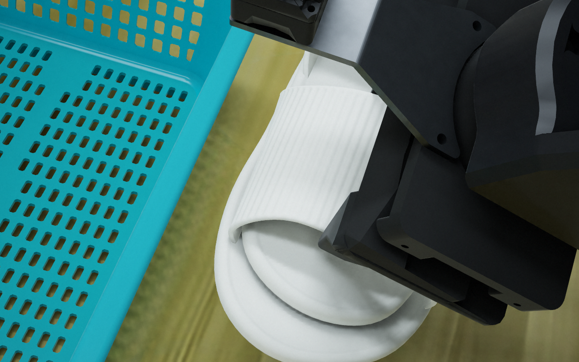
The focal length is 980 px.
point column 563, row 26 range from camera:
10.1 inches
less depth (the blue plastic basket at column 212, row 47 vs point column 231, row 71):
point column 231, row 71
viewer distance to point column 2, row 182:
22.7 inches
